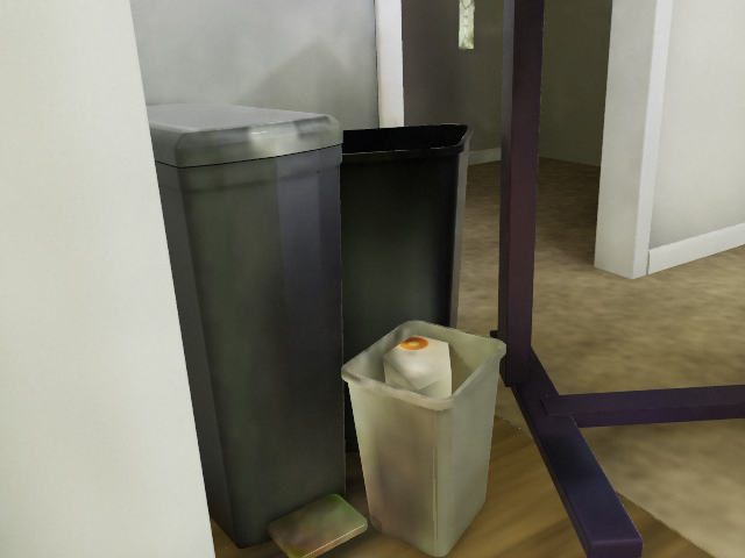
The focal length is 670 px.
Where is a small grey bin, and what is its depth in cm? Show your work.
Pixel: (412, 501)
Edges: (398, 540), (429, 322)
Apparent span = √((429 − 398)² + (540 − 322)²) = 220 px
True span ≈ 33.5 cm
Depth = focal length × true span ÷ apparent span = 670 × 33.5 ÷ 220 = 102.0 cm
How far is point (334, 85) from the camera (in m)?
1.345
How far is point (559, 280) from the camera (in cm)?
201.8
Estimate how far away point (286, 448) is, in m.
0.976
